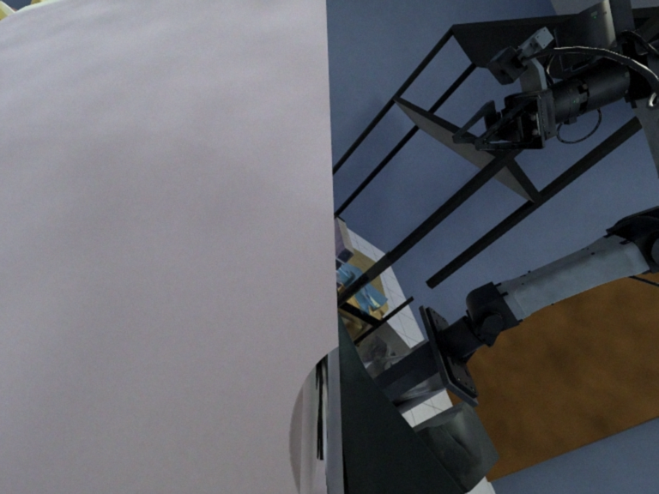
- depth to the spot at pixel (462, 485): 60 centimetres
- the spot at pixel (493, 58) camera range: 41 centimetres
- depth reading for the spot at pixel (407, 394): 92 centimetres
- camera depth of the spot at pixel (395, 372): 63 centimetres
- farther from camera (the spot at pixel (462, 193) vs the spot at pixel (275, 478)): the spot at pixel (462, 193)
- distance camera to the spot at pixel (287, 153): 3 centimetres
